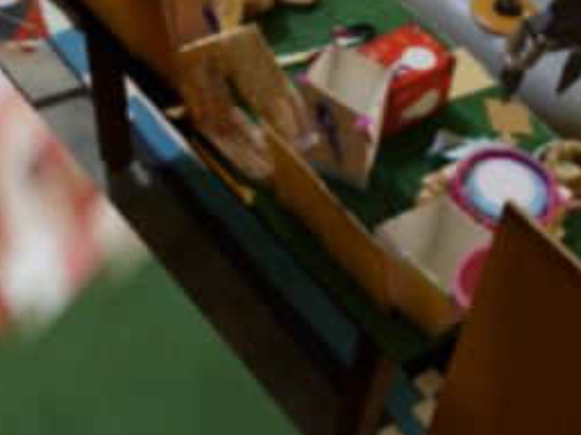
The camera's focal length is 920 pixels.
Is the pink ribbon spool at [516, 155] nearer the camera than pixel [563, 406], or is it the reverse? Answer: Pixel [563, 406] is closer.
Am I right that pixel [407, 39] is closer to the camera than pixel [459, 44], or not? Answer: yes
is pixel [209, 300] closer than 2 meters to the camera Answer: yes
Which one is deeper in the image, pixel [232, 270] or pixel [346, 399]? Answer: That would be pixel [232, 270].
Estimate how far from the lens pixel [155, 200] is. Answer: Roughly 1.360 meters from the viewpoint.
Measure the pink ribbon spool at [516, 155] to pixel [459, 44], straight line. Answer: 0.361 meters or so.
